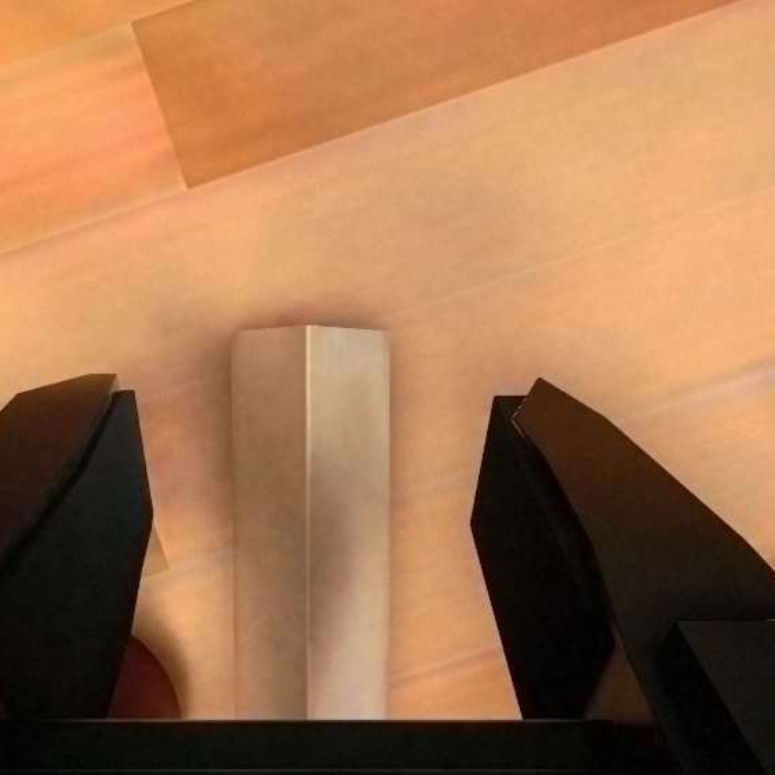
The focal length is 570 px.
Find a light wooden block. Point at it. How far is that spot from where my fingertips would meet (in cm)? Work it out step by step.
Where the fingertips would meet: pixel (312, 441), depth: about 7.6 cm
Light wooden block: pixel (338, 488), depth: about 8.2 cm
Ahead = object depth - fingertip depth = 8.2 - 7.6 = 0.6 cm
Right of the fingertips: about 0.4 cm
Down from the fingertips: about 0.7 cm
Straight-line distance = sqrt(ahead^2 + right^2 + down^2) = sqrt(0.6^2 + 0.4^2 + 0.7^2) = 1.0 cm
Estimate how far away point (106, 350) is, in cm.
9.7
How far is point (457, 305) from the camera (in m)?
0.10
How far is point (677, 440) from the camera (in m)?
0.10
